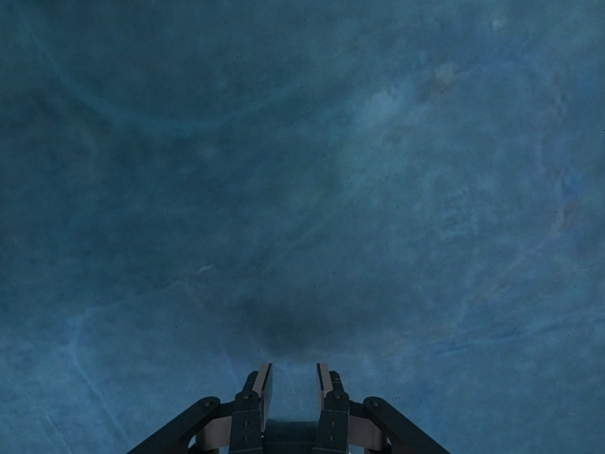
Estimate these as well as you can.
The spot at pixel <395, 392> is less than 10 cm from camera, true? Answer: no
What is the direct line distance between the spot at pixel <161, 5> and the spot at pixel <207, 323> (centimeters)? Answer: 20.3 cm
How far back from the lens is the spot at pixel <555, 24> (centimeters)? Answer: 16.9 cm
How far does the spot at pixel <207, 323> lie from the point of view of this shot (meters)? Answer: 0.212 m
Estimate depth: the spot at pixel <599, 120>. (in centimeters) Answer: 18.1 cm
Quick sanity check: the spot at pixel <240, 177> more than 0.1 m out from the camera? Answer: yes
